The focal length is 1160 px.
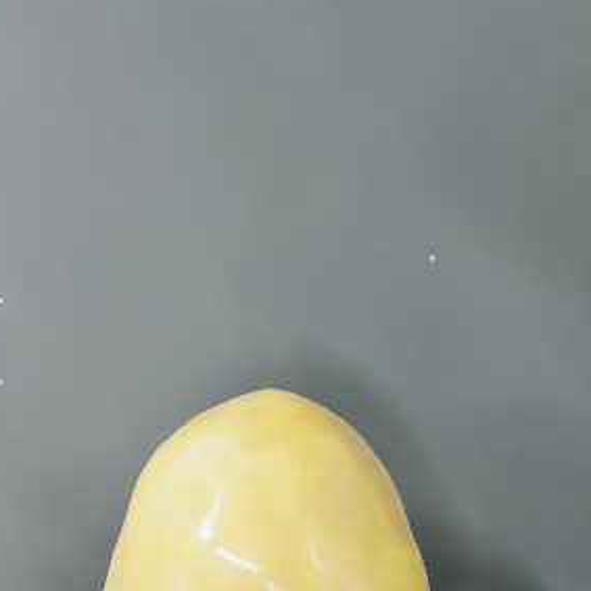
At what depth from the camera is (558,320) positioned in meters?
0.272

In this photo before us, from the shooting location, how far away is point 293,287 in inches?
10.76

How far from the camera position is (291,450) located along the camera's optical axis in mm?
184

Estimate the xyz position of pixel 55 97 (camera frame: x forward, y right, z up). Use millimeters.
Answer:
(288, -60, 50)

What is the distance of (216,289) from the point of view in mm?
273

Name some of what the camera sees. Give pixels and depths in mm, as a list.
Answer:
- yellow potato [266,564]: 176 mm

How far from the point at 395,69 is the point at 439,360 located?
0.251 ft

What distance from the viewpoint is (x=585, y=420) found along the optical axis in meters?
0.264

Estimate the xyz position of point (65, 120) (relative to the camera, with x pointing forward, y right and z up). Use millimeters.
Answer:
(286, -57, 44)

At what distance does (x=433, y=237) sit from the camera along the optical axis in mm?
278

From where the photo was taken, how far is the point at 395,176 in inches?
11.14

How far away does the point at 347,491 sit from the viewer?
0.609 ft

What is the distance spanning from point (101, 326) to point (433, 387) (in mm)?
78

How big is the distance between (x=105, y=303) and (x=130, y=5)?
81 mm

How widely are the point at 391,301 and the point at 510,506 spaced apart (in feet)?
0.177
